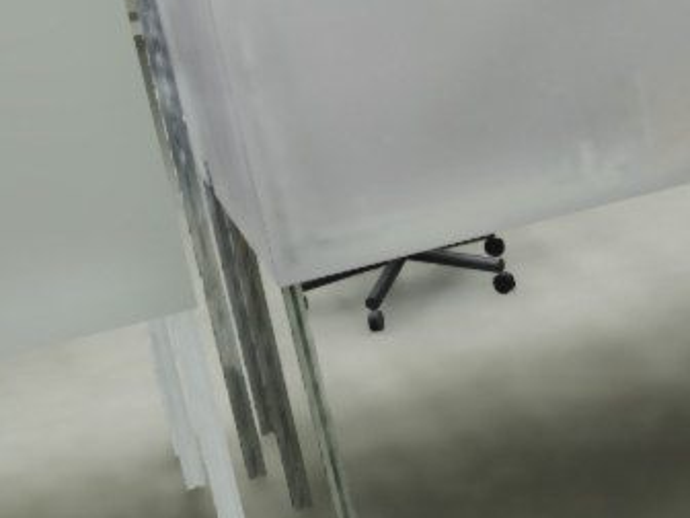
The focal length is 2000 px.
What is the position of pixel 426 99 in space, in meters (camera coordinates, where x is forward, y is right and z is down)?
(3.187, 0.129, -0.254)

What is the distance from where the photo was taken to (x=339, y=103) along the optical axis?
10.374 feet

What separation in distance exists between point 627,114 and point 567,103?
4.12 inches

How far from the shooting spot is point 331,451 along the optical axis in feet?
10.823

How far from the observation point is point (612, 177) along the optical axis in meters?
3.276

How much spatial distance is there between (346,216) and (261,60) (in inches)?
11.19

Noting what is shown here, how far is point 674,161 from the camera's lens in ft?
10.796

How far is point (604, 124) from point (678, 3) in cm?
23.0

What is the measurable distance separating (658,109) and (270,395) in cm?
116.5

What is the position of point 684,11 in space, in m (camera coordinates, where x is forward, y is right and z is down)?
(3.238, 0.554, -0.405)

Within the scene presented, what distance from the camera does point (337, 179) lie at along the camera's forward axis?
318.8cm

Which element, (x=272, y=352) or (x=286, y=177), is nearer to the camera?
(x=286, y=177)

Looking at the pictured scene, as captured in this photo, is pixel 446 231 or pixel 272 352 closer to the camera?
pixel 446 231

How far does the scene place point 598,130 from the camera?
10.674ft

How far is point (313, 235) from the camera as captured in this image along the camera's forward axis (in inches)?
125.98

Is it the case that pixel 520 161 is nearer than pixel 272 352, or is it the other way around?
pixel 520 161

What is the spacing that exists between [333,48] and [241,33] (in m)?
0.146

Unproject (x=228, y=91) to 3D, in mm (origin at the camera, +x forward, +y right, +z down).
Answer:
(3173, -182, -263)

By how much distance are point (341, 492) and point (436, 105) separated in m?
0.661

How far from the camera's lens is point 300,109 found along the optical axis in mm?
3152

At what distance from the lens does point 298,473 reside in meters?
4.127
